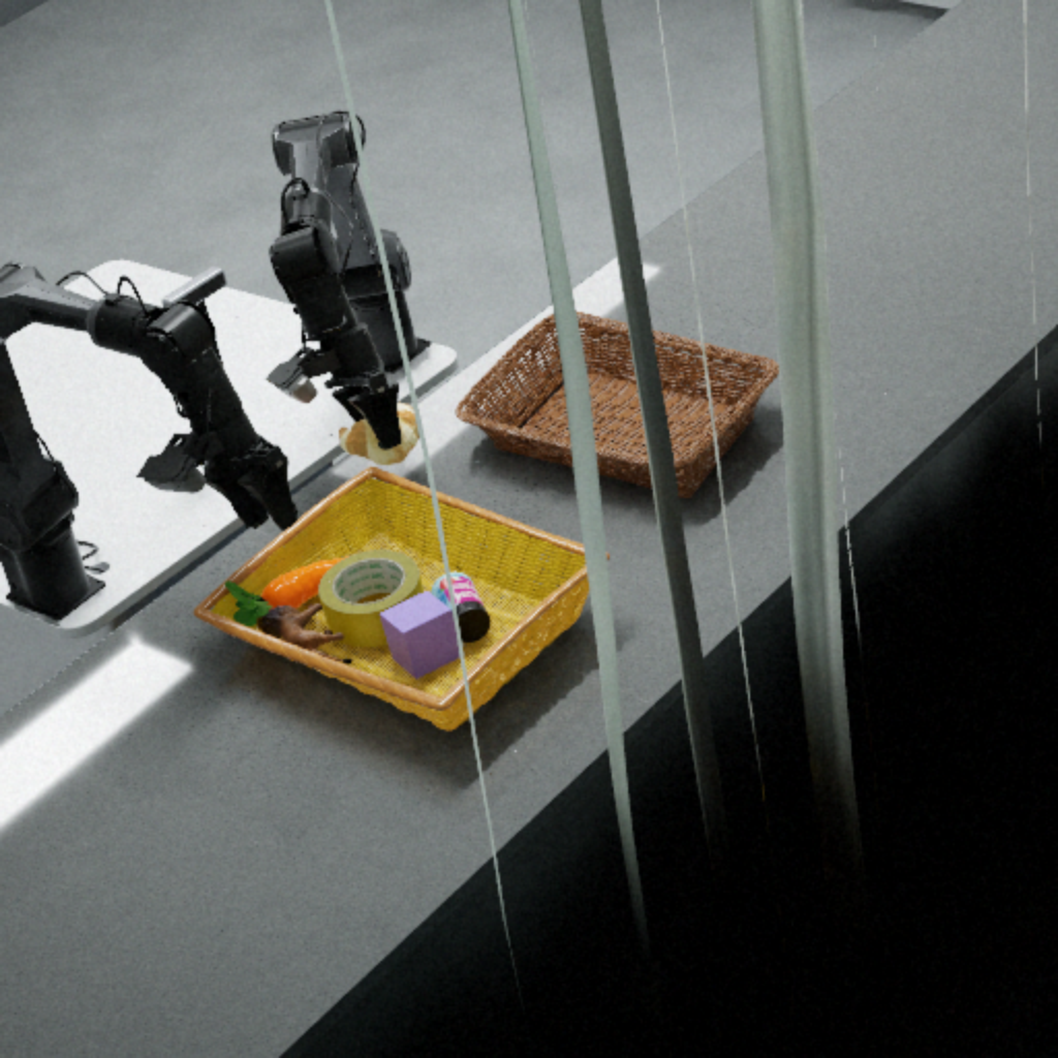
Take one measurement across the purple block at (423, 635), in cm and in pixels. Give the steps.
True span ≈ 7.6 cm
Opposite edges: (407, 601), (438, 667)
Span in pixels = √((438 − 407)² + (667 − 601)²) = 73 px
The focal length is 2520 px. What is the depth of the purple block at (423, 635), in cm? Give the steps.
Distance = focal length × true span ÷ span in pixels = 2520 × 7.6 ÷ 73 = 262.4 cm
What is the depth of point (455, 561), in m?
2.73
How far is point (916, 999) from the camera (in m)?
3.21
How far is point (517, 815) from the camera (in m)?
2.40
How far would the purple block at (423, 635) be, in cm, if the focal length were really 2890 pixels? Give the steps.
Distance = focal length × true span ÷ span in pixels = 2890 × 7.6 ÷ 73 = 300.9 cm
